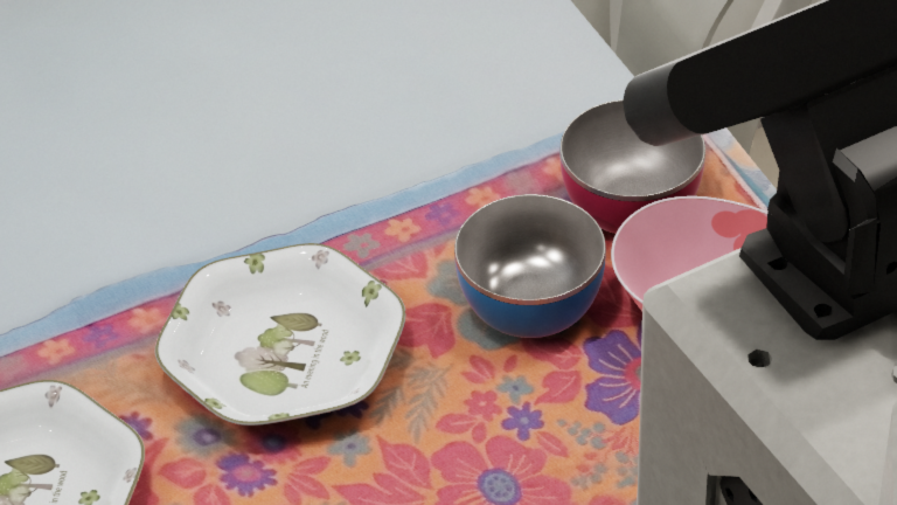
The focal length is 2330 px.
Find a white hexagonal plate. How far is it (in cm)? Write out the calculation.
Position in the image: (236, 341)
Edges: (156, 358), (405, 310)
Size in pixels = √((405 − 156)² + (358 − 310)²) = 254 px
Physical size ≈ 20.3 cm
Depth = focal length × physical size ÷ size in pixels = 2330 × 20.3 ÷ 254 = 186.2 cm
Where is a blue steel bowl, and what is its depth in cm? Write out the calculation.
Position in the image: (515, 283)
Edges: (455, 265), (604, 265)
Size in pixels = 604 − 455 = 149 px
Physical size ≈ 12.0 cm
Depth = focal length × physical size ÷ size in pixels = 2330 × 12.0 ÷ 149 = 187.7 cm
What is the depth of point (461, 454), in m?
1.82
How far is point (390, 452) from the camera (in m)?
1.82
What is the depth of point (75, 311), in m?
1.95
